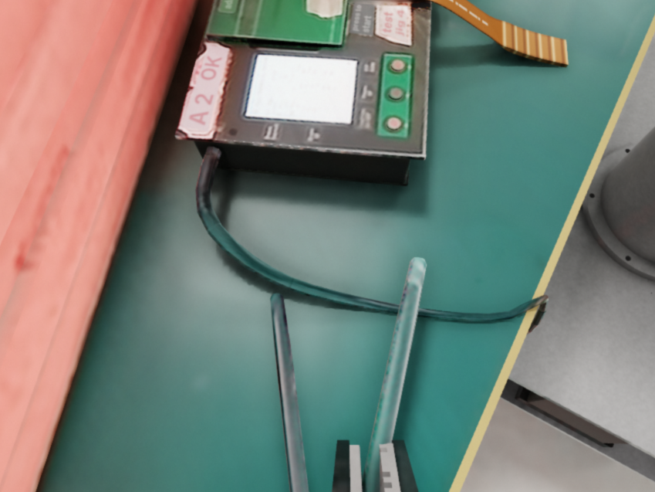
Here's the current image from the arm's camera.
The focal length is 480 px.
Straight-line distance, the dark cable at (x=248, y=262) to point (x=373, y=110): 76 mm.
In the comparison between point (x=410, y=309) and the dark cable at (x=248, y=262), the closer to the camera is point (x=410, y=309).
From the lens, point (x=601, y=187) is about 609 mm away.
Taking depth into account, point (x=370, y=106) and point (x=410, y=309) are 83 mm apart.
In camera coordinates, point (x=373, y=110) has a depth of 186 mm.
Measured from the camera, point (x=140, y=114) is 207 mm away.
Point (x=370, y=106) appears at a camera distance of 187 mm.
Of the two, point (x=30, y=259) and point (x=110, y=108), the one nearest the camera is point (x=30, y=259).
